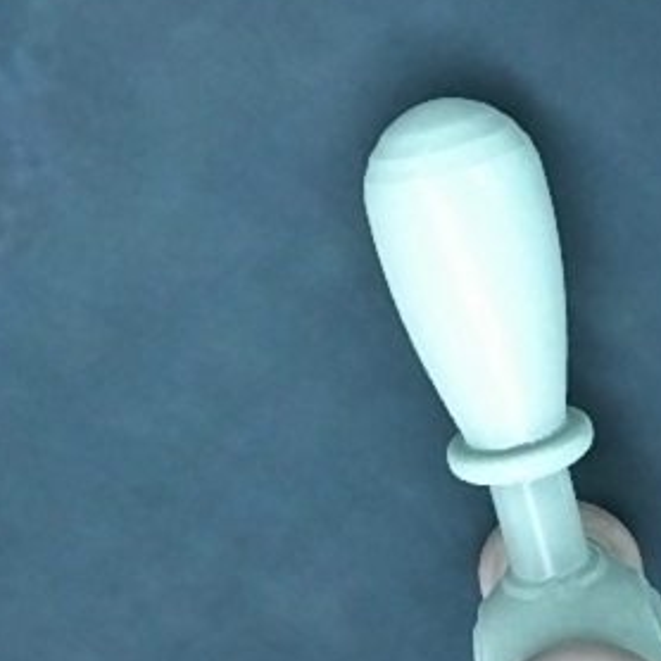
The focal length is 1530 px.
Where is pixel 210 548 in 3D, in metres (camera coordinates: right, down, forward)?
(-0.026, 0.047, 0.332)

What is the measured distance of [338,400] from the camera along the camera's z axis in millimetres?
312

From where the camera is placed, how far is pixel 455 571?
1.098ft

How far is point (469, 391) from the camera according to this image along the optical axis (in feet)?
0.883

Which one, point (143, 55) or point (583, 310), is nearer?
point (143, 55)

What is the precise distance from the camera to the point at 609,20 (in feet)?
0.882

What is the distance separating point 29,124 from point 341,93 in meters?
0.058

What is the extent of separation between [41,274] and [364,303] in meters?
0.063

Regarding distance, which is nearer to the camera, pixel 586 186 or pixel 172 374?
pixel 586 186

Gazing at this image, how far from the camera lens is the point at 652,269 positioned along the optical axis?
11.61 inches

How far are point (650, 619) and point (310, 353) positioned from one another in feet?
0.274

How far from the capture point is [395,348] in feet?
1.000

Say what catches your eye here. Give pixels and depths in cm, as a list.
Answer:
- mint green toy hammer (609, 631): 27.5 cm

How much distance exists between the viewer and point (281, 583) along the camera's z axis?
33.7 centimetres

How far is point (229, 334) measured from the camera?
0.996ft

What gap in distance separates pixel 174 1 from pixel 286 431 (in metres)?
0.094

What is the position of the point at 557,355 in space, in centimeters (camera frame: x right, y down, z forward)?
(4.0, 0.4, 27.0)
